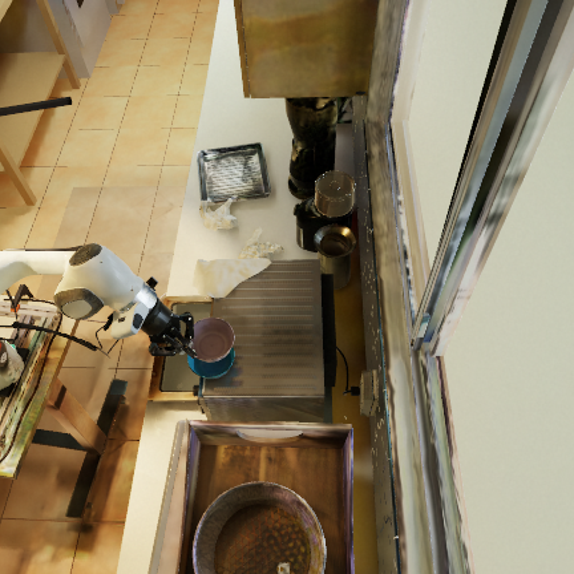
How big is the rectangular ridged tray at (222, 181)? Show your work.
Real span ≈ 21.3 cm
Opposite edges: (204, 178), (260, 170)
Span in the image = sqrt((260 - 204)^2 + (178 - 170)^2) = 57 px
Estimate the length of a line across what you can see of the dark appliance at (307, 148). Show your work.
Real span ≈ 14.6 cm
Opposite edges: (292, 148), (334, 148)
Span in the image = 334 - 292 = 42 px
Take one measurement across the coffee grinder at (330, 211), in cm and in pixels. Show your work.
Real span ≈ 18.6 cm
Opposite edges: (293, 209), (351, 213)
Span in the image = sqrt((351 - 293)^2 + (213 - 209)^2) = 58 px
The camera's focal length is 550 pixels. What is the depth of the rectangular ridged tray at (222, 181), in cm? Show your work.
Distance = focal length * real span / span in the image = 550 * 21.3 / 57 = 205.5 cm
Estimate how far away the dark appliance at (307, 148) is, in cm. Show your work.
Distance = focal length * real span / span in the image = 550 * 14.6 / 42 = 191.2 cm
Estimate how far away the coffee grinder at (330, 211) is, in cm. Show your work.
Distance = focal length * real span / span in the image = 550 * 18.6 / 58 = 176.4 cm
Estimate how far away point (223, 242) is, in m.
1.926
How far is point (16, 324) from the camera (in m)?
1.299
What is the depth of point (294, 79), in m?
1.613
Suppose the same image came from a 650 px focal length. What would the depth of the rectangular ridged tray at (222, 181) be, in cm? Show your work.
Distance = focal length * real span / span in the image = 650 * 21.3 / 57 = 242.9 cm
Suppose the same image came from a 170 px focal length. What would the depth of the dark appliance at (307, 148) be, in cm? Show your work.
Distance = focal length * real span / span in the image = 170 * 14.6 / 42 = 59.1 cm
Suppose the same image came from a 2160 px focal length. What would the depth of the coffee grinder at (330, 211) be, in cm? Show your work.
Distance = focal length * real span / span in the image = 2160 * 18.6 / 58 = 692.7 cm
